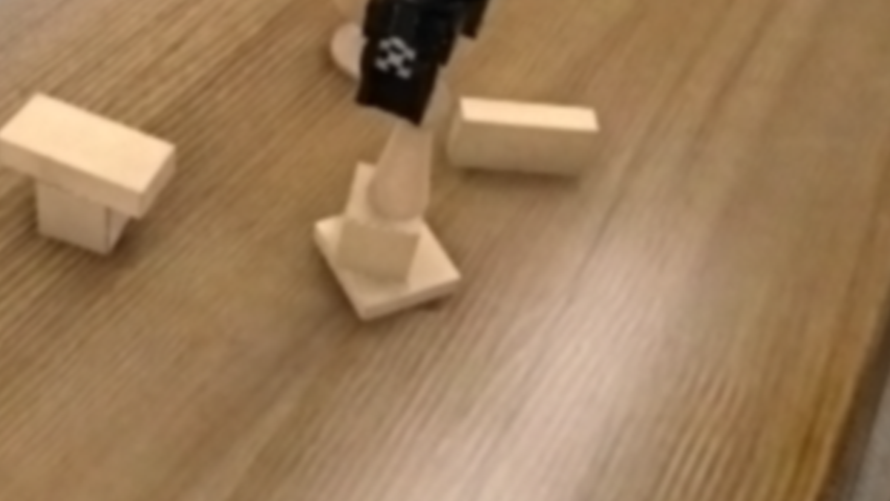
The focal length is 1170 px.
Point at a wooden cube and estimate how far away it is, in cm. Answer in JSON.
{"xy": [102, 228], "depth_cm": 44.6}
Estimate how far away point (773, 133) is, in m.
0.564
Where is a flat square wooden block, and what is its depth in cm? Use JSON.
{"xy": [370, 289], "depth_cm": 45.2}
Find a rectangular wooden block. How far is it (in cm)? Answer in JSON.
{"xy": [125, 182], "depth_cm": 42.5}
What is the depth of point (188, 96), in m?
0.524
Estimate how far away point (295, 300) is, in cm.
45.4
